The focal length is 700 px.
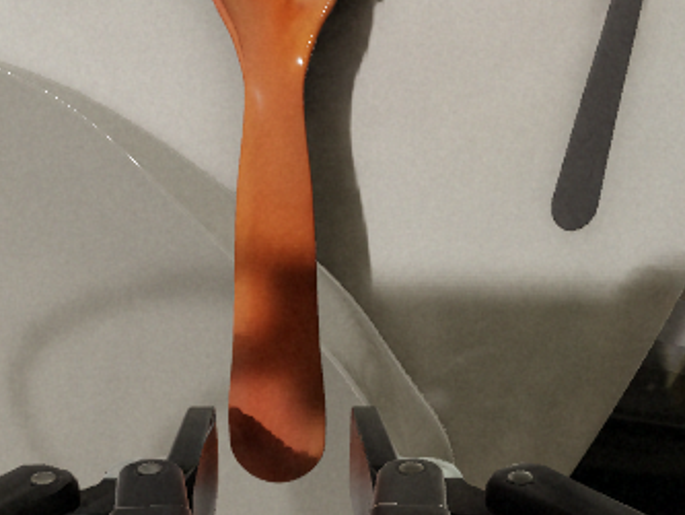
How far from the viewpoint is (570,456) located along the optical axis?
24.2 centimetres

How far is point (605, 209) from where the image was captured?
0.199 m

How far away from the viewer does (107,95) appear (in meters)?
0.172

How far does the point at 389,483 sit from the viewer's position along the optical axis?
4.45 inches

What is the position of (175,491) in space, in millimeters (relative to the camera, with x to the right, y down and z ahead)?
(-27, 38, 107)

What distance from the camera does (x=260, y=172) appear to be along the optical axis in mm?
154

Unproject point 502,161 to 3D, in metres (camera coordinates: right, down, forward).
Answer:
(0.045, -0.026, 0.189)

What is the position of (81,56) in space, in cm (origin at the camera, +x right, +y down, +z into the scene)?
(-6.7, -5.2, 16.6)

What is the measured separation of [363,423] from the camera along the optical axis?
0.490 feet

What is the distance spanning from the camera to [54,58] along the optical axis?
16.6 centimetres

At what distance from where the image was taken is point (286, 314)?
0.531 ft

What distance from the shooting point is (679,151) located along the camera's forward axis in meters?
0.191
